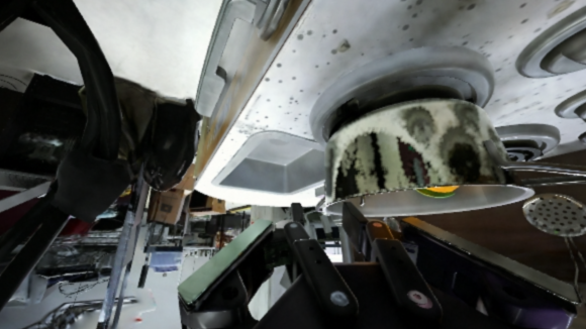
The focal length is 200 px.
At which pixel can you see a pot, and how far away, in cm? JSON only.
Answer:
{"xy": [388, 145], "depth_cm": 12.4}

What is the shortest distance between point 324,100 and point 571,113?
0.685 feet

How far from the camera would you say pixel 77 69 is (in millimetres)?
795

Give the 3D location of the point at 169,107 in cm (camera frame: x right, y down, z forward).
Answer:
(-59.4, -27.3, 93.5)

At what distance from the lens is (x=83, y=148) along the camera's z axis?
0.194 ft

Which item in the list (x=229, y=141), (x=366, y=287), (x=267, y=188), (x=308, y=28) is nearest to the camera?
(x=366, y=287)

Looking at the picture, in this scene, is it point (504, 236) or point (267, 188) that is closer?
point (504, 236)

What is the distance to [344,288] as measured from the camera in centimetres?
7.1

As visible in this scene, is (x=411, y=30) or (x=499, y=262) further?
(x=411, y=30)

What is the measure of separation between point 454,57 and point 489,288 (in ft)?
0.384

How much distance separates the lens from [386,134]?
12.7 centimetres

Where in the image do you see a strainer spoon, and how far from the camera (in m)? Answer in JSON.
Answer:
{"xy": [535, 212], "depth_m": 0.249}

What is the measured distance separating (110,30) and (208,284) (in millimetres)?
974

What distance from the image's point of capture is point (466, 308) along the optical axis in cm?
7.3

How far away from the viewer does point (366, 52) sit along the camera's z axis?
0.413ft

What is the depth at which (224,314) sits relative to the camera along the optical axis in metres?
0.066

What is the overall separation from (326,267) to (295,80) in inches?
4.68

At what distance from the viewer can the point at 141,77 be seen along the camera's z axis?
0.850 meters

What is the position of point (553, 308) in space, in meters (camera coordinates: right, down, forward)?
(0.084, 0.046, 0.071)
